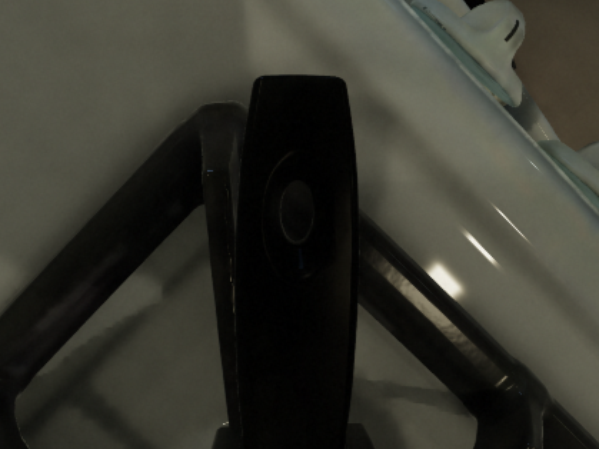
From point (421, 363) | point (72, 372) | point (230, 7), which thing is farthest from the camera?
point (72, 372)

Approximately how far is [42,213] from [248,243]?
10.6 cm

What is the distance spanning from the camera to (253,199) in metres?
0.113

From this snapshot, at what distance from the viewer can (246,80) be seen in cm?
19.0

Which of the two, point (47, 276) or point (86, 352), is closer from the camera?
point (47, 276)

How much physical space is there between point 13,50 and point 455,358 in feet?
0.519

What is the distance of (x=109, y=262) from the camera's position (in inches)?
7.54

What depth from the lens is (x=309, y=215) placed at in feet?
0.624

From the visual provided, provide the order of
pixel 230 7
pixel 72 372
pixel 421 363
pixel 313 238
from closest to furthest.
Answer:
pixel 313 238
pixel 230 7
pixel 421 363
pixel 72 372

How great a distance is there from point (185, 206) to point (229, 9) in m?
0.058

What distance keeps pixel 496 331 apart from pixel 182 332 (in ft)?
0.351

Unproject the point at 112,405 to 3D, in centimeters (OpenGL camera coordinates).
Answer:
(-6.9, -6.6, -23.9)

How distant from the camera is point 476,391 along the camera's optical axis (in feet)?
0.673

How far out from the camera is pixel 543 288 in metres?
0.204

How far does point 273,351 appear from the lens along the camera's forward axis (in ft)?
0.391

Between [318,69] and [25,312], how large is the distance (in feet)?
0.367

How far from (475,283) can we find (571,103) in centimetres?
100.6

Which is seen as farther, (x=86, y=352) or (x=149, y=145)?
(x=86, y=352)

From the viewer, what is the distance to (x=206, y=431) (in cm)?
24.1

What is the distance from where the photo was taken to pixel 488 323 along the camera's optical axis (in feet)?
0.681

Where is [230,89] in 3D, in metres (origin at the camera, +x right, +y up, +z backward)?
(-0.020, 0.039, -0.191)

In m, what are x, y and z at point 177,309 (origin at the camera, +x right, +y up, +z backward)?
(-0.043, -0.030, -0.232)

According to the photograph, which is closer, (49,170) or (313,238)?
(313,238)
